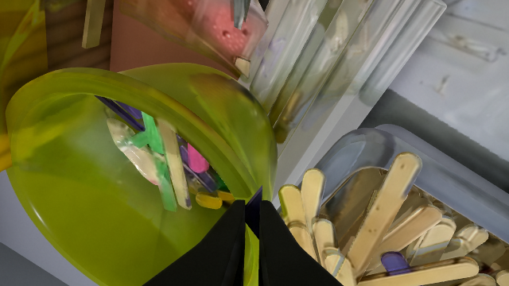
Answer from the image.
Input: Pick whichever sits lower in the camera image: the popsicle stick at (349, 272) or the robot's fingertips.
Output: The popsicle stick at (349, 272).
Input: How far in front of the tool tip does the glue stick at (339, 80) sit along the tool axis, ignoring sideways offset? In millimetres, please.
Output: 79 millimetres.
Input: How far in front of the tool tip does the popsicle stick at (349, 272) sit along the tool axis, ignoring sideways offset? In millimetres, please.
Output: 25 millimetres.
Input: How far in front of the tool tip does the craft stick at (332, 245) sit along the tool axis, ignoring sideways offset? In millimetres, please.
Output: 33 millimetres.
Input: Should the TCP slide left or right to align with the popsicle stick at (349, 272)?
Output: Right.
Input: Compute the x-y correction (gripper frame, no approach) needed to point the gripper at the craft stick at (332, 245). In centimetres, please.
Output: 3.3 centimetres to the right / 4.3 centimetres down.
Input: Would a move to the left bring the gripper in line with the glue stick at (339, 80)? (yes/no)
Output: No.
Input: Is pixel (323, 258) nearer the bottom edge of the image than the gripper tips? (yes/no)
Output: Yes.
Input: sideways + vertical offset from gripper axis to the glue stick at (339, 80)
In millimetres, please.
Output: 38 millimetres to the right / 15 millimetres up.
